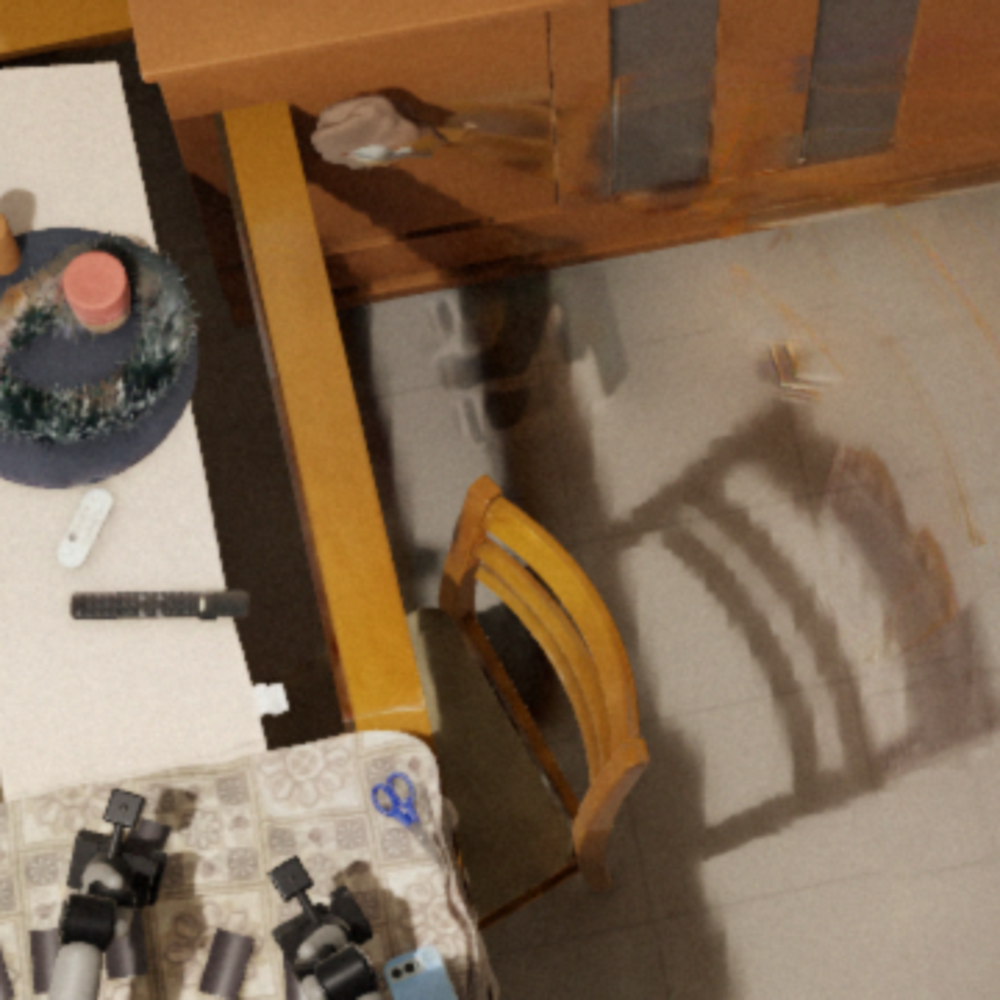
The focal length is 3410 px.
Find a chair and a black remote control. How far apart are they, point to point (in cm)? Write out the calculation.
Chair: at (495, 829), depth ≈ 464.6 cm
Black remote control: at (129, 609), depth ≈ 438.4 cm
Difference in the image plane ≈ 55.0 cm
Depth difference = 464.6 - 438.4 = 26.2 cm
Total distance = √(difference in the image plane² + depth difference²) = √(55.0² + 26.2²) = 60.9 cm
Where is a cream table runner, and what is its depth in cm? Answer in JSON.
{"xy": [159, 715], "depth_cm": 436.0}
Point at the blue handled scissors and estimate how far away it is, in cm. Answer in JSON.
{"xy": [406, 815], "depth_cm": 429.9}
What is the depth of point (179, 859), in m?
4.301
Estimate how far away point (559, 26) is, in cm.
454.9
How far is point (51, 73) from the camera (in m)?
4.622
